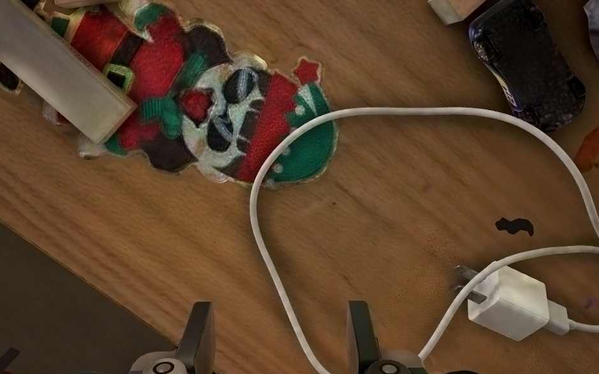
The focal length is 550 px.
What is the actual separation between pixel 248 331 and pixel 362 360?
0.148 meters

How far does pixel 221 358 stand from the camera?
301mm

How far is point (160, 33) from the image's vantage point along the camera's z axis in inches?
10.43

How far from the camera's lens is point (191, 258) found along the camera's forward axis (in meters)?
0.289

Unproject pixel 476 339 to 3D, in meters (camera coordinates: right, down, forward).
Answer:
(0.098, 0.084, 0.305)

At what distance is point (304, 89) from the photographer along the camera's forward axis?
0.896ft

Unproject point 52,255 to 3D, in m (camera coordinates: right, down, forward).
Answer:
(-0.128, 0.035, 0.286)

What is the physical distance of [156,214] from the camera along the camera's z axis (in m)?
0.283

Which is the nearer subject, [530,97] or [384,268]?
[530,97]

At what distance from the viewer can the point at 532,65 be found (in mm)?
252

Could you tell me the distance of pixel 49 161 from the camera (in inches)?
10.85

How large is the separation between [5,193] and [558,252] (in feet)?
0.917

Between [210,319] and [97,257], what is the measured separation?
125 mm

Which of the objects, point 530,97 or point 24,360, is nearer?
point 530,97

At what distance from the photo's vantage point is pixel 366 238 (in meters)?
0.290

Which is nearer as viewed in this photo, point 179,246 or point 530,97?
point 530,97

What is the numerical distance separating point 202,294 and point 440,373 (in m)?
0.139
